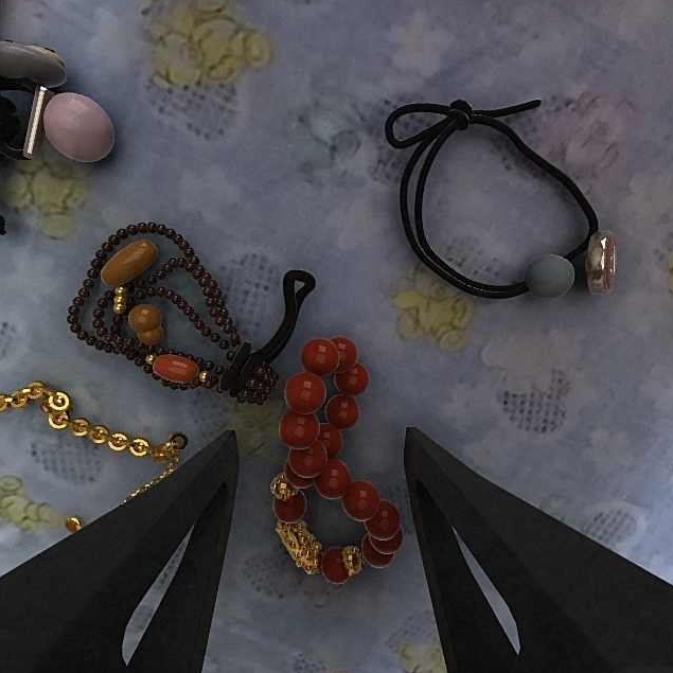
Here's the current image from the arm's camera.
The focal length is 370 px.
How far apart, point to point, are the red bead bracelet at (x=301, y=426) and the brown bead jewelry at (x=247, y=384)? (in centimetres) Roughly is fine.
2

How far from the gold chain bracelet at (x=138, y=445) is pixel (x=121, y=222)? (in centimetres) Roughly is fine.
7

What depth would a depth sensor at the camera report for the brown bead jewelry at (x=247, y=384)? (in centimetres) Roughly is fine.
10

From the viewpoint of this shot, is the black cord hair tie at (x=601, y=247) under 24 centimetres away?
yes

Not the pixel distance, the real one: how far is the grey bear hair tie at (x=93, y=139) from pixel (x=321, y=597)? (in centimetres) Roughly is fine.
16

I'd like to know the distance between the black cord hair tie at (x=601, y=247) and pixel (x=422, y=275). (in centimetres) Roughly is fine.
5

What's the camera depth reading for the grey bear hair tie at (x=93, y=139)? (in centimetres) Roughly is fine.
9

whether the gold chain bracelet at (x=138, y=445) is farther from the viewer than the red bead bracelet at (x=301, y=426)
yes

